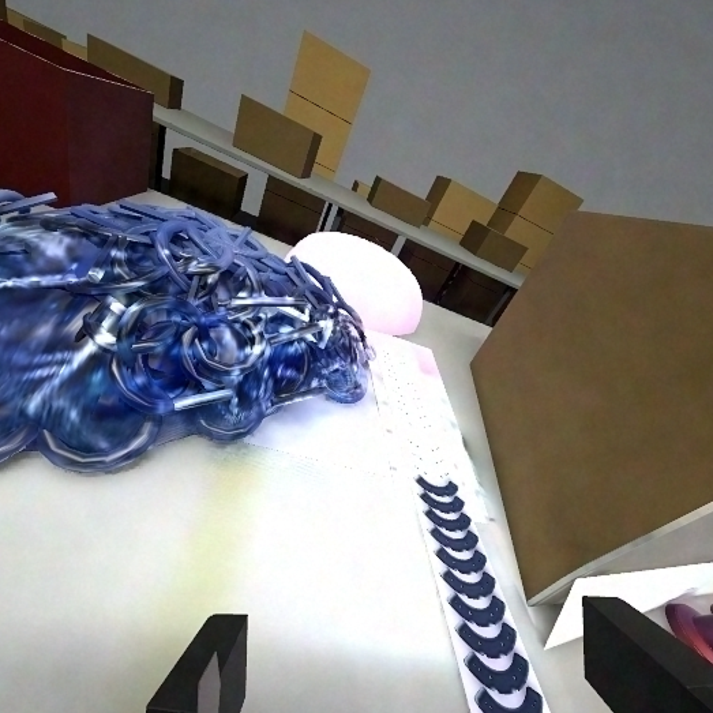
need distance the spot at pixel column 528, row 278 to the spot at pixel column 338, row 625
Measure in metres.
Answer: About 0.624 m
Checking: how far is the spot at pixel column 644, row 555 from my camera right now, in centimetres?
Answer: About 25.6 cm
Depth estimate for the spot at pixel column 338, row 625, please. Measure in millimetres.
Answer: About 217 mm
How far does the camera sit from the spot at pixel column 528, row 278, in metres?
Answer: About 0.629 m
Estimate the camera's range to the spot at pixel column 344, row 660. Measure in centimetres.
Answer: About 20.2 cm
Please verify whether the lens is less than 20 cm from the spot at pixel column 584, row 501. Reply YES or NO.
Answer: NO
